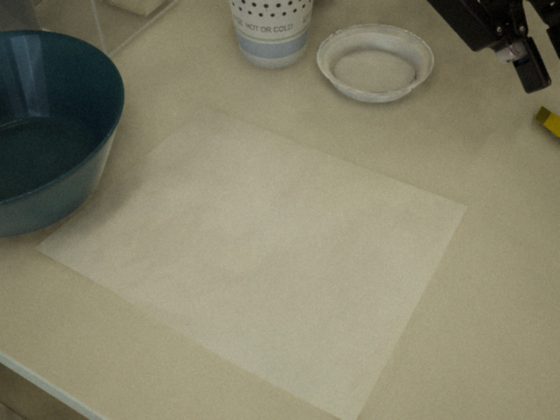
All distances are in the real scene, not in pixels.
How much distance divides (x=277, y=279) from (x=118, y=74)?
179 millimetres

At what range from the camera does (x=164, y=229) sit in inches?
18.20

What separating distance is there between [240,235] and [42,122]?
195 millimetres

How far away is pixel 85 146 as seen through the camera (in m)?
0.51

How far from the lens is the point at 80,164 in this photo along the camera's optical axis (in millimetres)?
411

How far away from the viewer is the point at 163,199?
1.570 feet

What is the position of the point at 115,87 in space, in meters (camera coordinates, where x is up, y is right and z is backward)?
(0.085, -0.114, -0.468)

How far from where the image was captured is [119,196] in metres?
0.48

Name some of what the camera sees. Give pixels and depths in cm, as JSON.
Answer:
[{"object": "shallow round white dish", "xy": [367, 52], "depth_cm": 58.1}, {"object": "white rectangular sheet", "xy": [351, 275], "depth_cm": 43.4}]

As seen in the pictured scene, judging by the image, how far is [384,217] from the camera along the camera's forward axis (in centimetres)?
46.3

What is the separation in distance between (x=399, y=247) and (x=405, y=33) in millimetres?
219

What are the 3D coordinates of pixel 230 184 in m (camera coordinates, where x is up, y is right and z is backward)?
(0.019, -0.036, -0.487)

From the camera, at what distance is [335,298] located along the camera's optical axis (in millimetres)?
422

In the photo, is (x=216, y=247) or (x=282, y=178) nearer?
(x=216, y=247)

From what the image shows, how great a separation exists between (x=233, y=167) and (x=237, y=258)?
0.271 feet

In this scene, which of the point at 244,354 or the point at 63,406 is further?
the point at 63,406

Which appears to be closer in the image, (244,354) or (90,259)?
(244,354)

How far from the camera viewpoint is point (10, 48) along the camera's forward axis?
50.6cm
